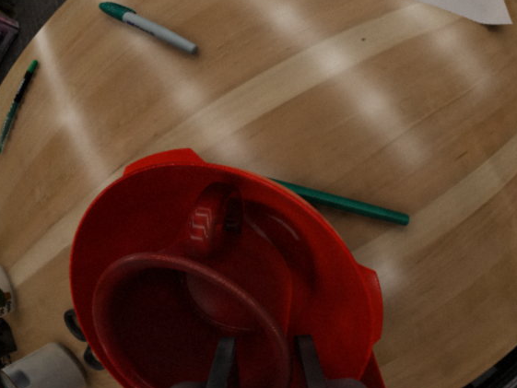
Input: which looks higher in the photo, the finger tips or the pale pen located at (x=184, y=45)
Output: The pale pen located at (x=184, y=45)
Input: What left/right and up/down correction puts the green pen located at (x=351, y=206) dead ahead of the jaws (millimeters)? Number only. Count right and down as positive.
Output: [+51, -55]
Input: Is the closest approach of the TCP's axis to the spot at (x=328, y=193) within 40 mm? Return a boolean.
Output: False
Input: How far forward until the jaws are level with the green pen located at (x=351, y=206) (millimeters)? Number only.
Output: 56
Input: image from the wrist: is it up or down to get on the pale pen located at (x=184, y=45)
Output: up
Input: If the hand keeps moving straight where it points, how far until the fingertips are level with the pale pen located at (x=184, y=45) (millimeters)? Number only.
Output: 74
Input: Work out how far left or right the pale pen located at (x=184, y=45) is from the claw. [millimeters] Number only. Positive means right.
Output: -57
